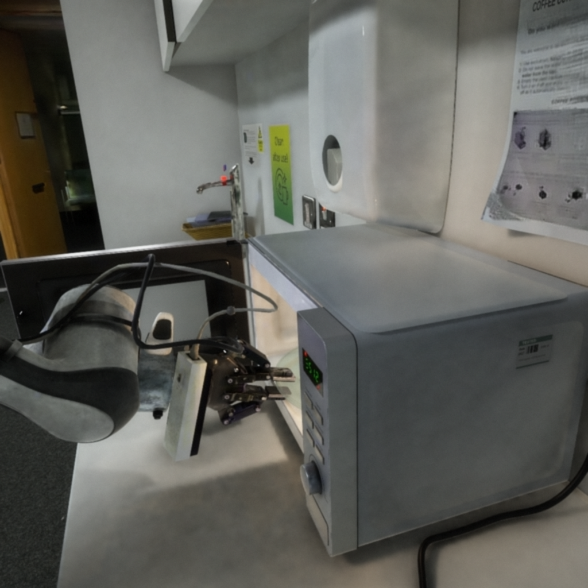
Operator: What's the depth to the microwave power cord seen at column 503, row 517? [inches]
Robot: Roughly 20.3 inches
Operator: What's the depth to the spot at column 455, row 213? [inches]
Robot: Roughly 27.4 inches
Operator: What's the depth to the spot at column 458, row 581? [inches]
Robot: Roughly 18.1 inches
Operator: What's the depth to the spot at column 176, row 489? [inches]
Robot: Roughly 23.5 inches
Operator: What's the depth to the spot at column 180, row 440? [inches]
Robot: Roughly 22.1 inches
Operator: What's the depth to the spot at column 73, row 65? [inches]
Robot: Roughly 64.4 inches
